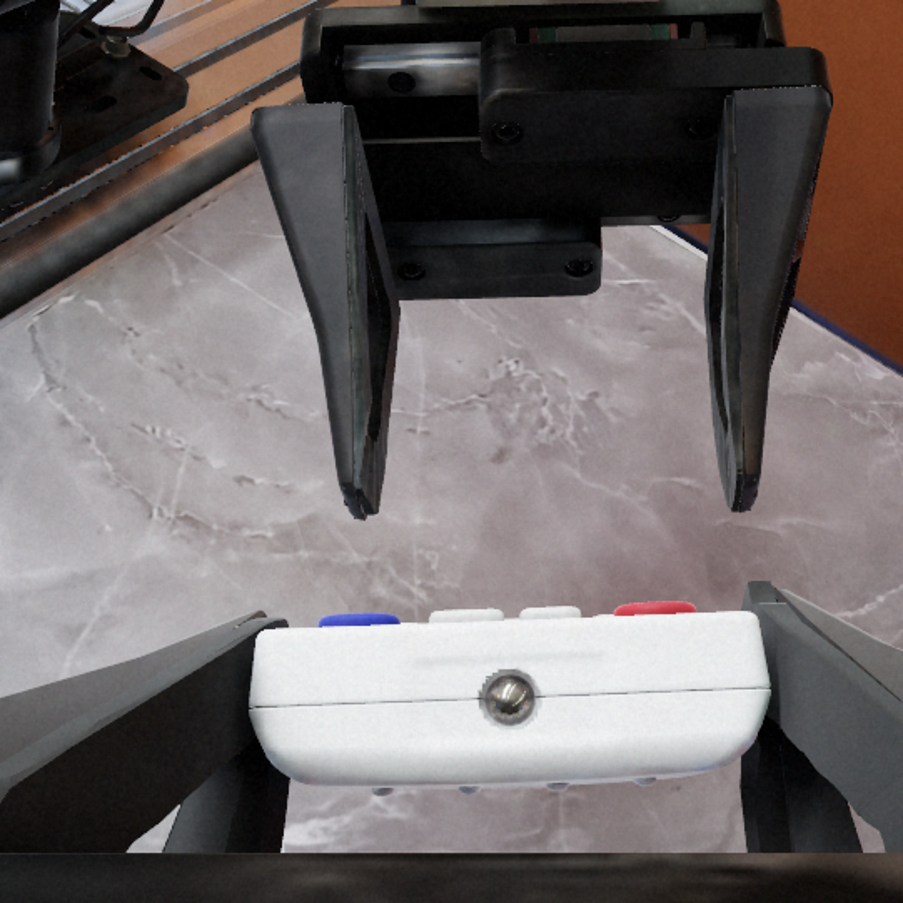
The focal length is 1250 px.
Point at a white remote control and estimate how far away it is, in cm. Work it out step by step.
Position in the image: (322, 681)
Edges: (248, 709), (770, 690)
Apparent size = √((770 − 248)² + (709 − 690)²) = 522 px
True size ≈ 4.8 cm
Distance = focal length × true size ÷ apparent size = 1250 × 4.8 ÷ 522 = 11.5 cm
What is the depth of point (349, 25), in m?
0.261
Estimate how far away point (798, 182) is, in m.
0.243
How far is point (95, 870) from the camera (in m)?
0.060
